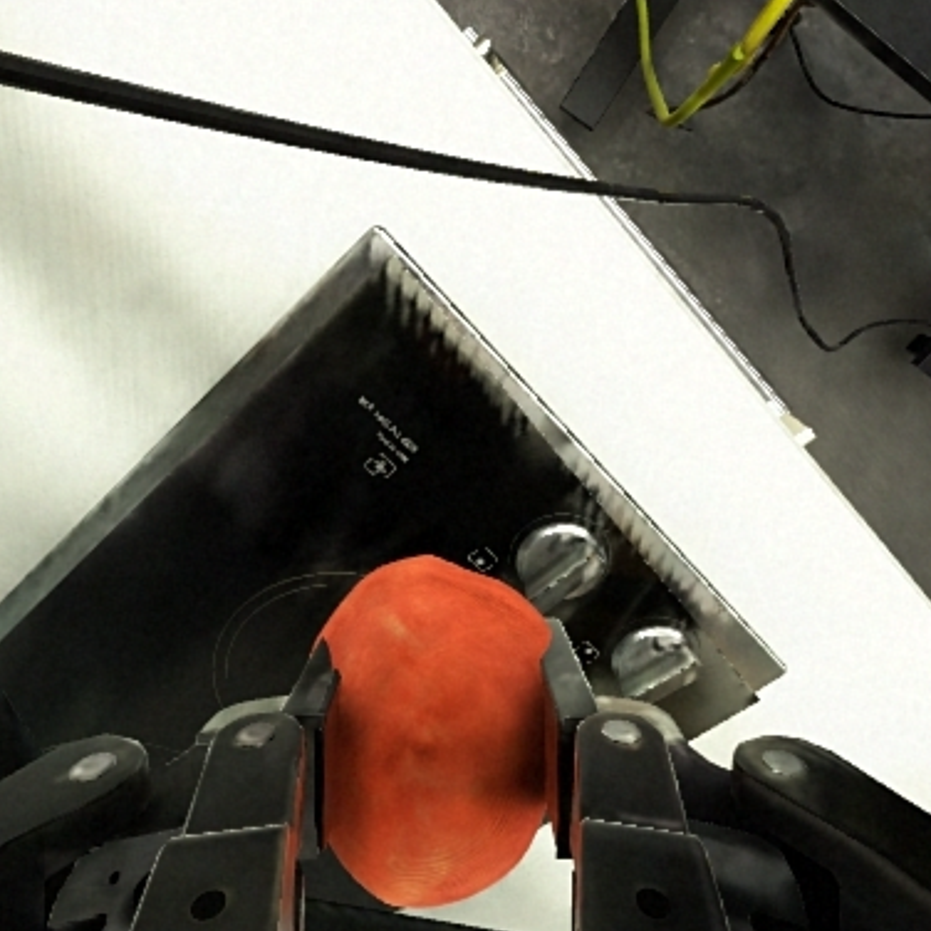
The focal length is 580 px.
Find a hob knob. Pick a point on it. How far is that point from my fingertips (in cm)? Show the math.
Where the fingertips would meet: at (443, 667), depth ≈ 12.3 cm
Hob knob: at (548, 553), depth ≈ 27.0 cm
Forward = object depth - fingertip depth = 27.0 - 12.3 = 14.7 cm
Right of the fingertips ≈ 4.6 cm
Down from the fingertips ≈ 1.6 cm
Total distance = √(forward² + right² + down²) = √(14.7² + 4.6² + 1.6²) = 15.5 cm
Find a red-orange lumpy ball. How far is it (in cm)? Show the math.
Position in the image: (424, 768)
Opposite edges: (336, 729), (544, 735)
Size in pixels = √((544 - 336)² + (735 - 729)²) = 208 px
Actual size ≈ 3.4 cm
Depth = focal length · actual size / size in pixels = 580 · 3.4 / 208 = 9.5 cm
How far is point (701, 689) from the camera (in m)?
0.30
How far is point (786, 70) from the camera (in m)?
0.98
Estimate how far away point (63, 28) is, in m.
0.21
